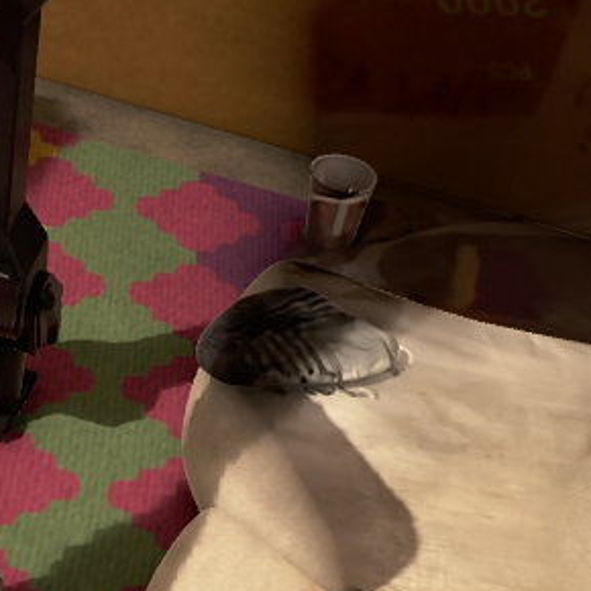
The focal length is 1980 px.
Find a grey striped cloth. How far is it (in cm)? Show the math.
Location: (290, 323)
Edges: (199, 339), (383, 330)
Size in pixels = sqrt((383 - 199)^2 + (339 - 330)^2) = 184 px
True size: about 12.5 cm
Distance = focal length * true size / size in pixels = 1980 * 12.5 / 184 = 134.5 cm
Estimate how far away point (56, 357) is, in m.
1.348
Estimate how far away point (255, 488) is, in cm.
119.6
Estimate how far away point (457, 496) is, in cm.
122.3
